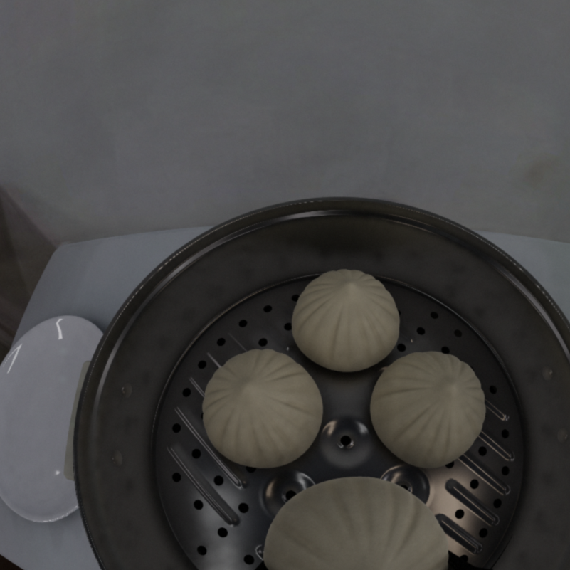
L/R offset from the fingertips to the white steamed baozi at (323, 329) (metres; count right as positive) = -0.014
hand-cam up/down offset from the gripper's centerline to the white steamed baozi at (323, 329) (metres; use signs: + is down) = -0.099
